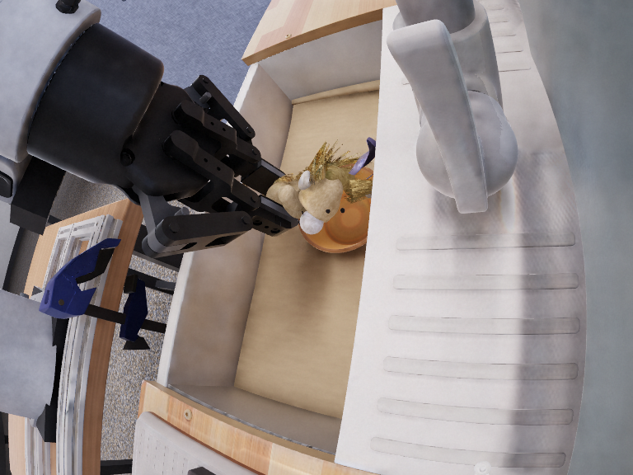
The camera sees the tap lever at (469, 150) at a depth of 6.8 cm.
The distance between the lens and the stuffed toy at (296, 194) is 20.0 cm.
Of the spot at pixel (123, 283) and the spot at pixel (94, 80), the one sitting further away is the spot at pixel (123, 283).
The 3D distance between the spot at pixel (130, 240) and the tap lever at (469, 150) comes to 34.6 cm.
